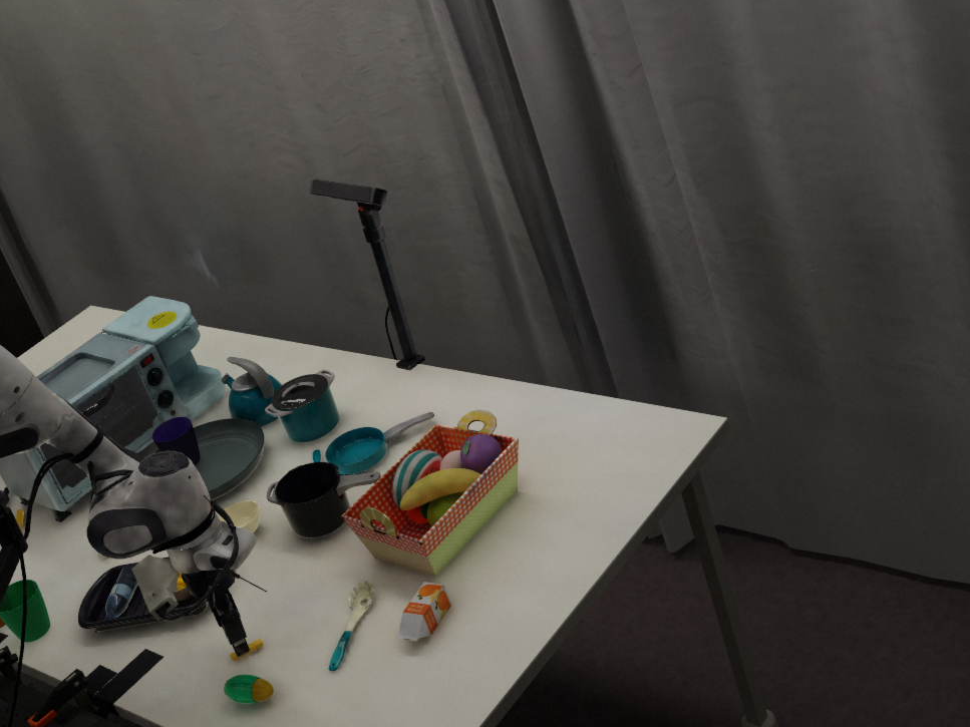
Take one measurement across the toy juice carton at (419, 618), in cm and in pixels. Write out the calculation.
Real size ≈ 10.2 cm
Edge pixels: (406, 639), (443, 584)
Apparent size = √((443 - 406)² + (639 - 584)²) = 66 px
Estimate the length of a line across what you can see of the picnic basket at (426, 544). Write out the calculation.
Real size ≈ 28.9 cm
Edge pixels: (375, 558), (502, 435)
Apparent size = √((502 - 375)² + (558 - 435)²) = 177 px
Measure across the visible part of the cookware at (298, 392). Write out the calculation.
Real size ≈ 11.2 cm
Edge pixels: (271, 403), (327, 381)
Apparent size = √((327 - 271)² + (403 - 381)²) = 60 px
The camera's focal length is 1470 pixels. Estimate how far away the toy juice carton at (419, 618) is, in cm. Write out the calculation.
Depth = focal length × real size / apparent size = 1470 × 10.2 / 66 = 227.2 cm
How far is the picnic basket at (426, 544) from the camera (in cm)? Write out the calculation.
Depth = focal length × real size / apparent size = 1470 × 28.9 / 177 = 240.0 cm
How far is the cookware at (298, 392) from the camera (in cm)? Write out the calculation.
Depth = focal length × real size / apparent size = 1470 × 11.2 / 60 = 274.4 cm
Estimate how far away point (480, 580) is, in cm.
230.5
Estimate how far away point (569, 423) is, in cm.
261.4
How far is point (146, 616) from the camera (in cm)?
241.4
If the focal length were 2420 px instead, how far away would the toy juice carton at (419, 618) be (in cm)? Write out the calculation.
Depth = focal length × real size / apparent size = 2420 × 10.2 / 66 = 374.0 cm
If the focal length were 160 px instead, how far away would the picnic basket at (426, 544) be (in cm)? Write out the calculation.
Depth = focal length × real size / apparent size = 160 × 28.9 / 177 = 26.1 cm
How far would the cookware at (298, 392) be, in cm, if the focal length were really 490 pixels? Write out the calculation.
Depth = focal length × real size / apparent size = 490 × 11.2 / 60 = 91.5 cm
